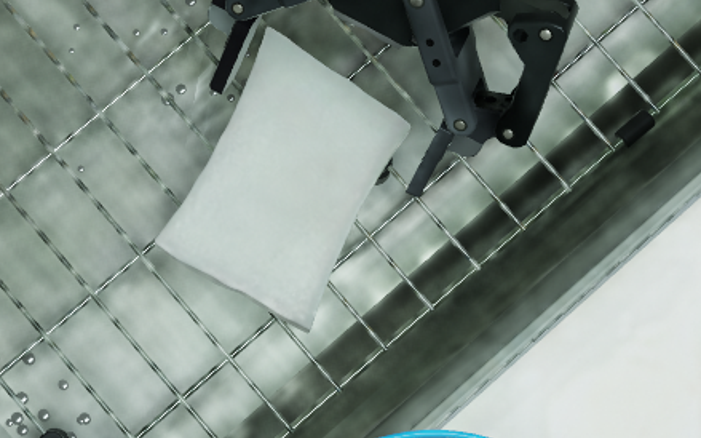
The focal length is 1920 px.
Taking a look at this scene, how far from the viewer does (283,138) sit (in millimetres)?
827

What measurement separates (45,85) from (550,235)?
0.786 feet

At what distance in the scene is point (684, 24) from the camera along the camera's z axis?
0.90 meters

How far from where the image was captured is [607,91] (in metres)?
0.89

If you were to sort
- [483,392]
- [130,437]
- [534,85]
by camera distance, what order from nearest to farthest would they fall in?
[483,392] → [534,85] → [130,437]

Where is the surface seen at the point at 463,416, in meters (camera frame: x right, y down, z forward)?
(0.036, 0.063, 0.618)

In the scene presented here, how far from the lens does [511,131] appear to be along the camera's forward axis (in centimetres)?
76.0

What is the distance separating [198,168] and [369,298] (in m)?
0.10

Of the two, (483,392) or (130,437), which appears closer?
(483,392)

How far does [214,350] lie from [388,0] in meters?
0.20

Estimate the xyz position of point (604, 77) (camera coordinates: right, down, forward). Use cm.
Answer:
(11.7, -6.5, 89.2)

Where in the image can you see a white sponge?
(261, 189)

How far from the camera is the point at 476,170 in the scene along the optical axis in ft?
2.89

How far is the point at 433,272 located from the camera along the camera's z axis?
0.87m

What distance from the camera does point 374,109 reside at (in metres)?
0.83

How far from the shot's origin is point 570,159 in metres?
0.88

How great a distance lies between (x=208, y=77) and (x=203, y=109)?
0.01 meters

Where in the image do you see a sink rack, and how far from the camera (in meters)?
(633,130), 0.858 meters

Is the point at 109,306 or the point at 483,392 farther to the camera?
the point at 109,306
